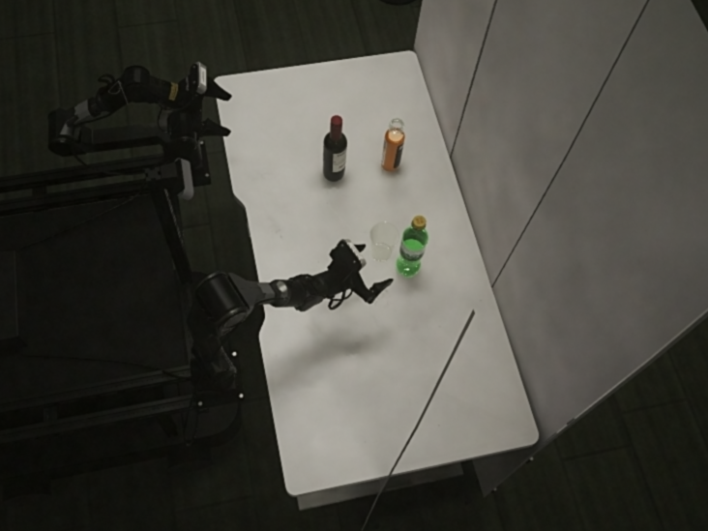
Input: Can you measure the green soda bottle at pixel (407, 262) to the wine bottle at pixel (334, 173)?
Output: 0.33 m.
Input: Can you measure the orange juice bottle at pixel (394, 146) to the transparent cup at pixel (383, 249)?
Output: 0.28 m.
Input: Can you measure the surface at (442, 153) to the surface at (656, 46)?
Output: 1.07 m.
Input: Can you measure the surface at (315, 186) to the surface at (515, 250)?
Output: 0.59 m.
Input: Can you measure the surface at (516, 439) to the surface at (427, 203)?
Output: 0.66 m.
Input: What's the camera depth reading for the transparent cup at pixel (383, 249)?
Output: 1.91 m.
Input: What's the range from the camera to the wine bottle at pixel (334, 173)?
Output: 2.05 m.
